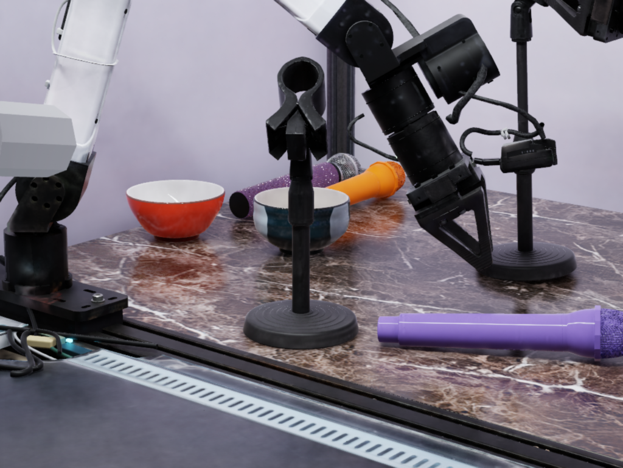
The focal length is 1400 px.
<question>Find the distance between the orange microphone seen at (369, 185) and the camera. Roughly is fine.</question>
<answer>1.8 meters.</answer>
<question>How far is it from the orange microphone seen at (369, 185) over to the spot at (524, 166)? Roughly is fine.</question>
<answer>0.5 meters.</answer>
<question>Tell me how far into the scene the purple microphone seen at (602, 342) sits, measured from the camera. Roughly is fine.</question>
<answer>1.3 meters.</answer>
